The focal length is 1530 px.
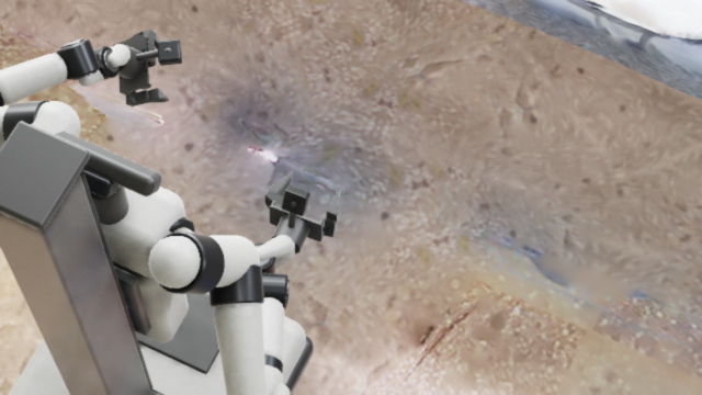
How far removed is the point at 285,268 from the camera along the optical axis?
330.4 centimetres

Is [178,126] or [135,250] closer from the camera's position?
[135,250]

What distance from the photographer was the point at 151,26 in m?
3.575

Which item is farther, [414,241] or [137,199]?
[414,241]

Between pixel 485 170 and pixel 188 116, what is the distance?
0.684 metres

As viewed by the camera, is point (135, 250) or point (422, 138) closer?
point (135, 250)

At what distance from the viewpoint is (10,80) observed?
2.652 m

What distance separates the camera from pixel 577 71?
11.585 ft

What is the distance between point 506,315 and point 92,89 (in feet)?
3.532

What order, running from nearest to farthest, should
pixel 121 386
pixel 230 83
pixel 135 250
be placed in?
pixel 135 250 → pixel 121 386 → pixel 230 83

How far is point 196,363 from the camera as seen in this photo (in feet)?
9.794

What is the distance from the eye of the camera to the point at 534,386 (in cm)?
318.9

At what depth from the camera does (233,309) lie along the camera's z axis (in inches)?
96.35

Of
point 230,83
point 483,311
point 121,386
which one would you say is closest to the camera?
point 121,386

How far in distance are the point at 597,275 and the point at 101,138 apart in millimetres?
1145

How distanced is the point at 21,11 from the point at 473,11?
1.064 meters

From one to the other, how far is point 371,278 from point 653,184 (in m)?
0.670

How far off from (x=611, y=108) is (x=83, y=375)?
1485 mm

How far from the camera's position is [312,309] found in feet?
10.700

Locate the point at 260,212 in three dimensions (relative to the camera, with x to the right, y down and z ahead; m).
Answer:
(-0.199, 0.033, 3.363)

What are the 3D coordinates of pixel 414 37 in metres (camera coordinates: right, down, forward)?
(0.147, -0.373, 3.568)

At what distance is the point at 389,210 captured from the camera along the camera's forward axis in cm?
336.9

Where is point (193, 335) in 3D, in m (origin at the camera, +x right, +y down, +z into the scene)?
(-0.311, 0.272, 3.011)
